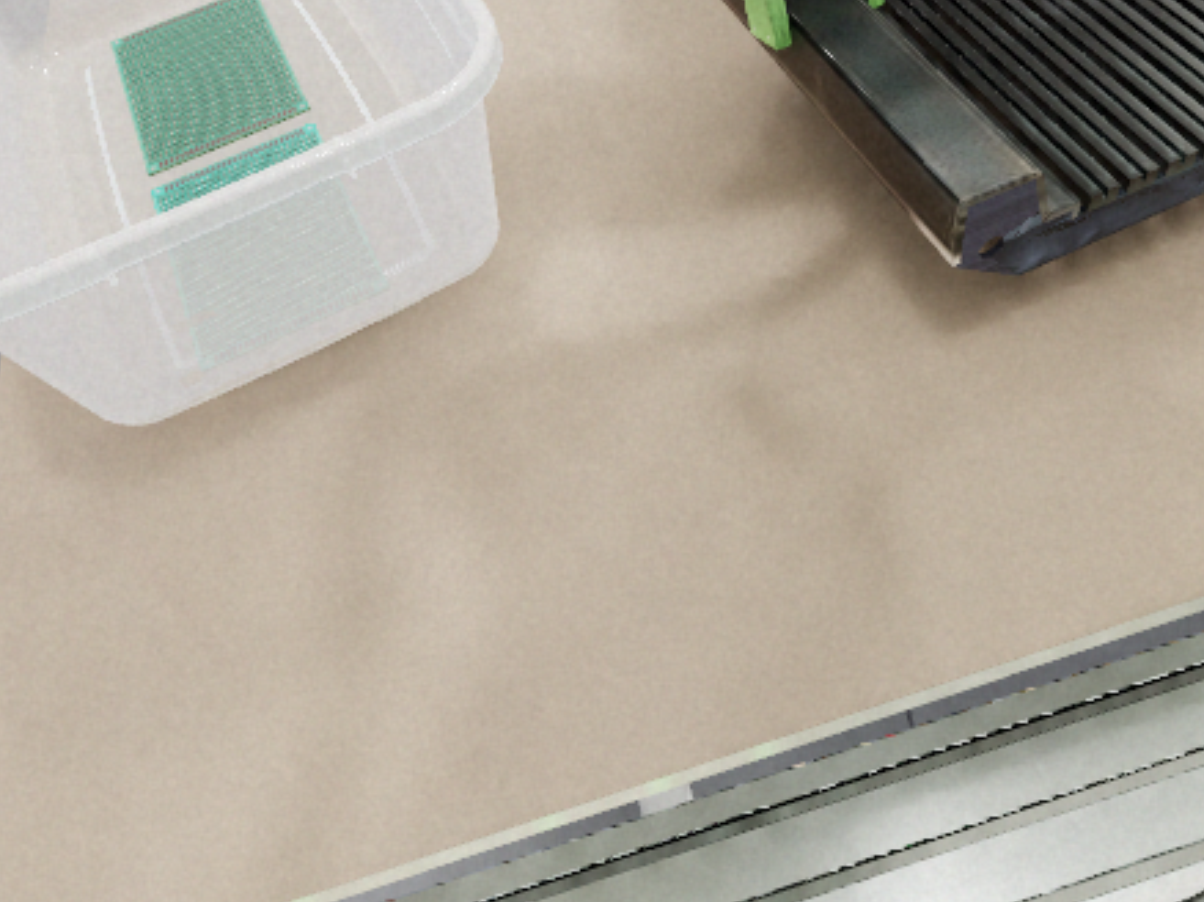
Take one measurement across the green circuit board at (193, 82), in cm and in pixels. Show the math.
Physical size ≈ 8.0 cm
Edge pixels: (129, 110), (281, 46)
Size in pixels = √((281 - 129)² + (110 - 46)²) = 165 px
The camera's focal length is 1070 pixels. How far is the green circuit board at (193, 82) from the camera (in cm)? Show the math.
Depth = focal length × physical size / size in pixels = 1070 × 8.0 / 165 = 51.9 cm
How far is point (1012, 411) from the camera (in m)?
0.368
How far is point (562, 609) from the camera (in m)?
0.347
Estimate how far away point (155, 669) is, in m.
0.353
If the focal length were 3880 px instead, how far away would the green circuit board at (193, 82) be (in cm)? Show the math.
Depth = focal length × physical size / size in pixels = 3880 × 8.0 / 165 = 188.1 cm
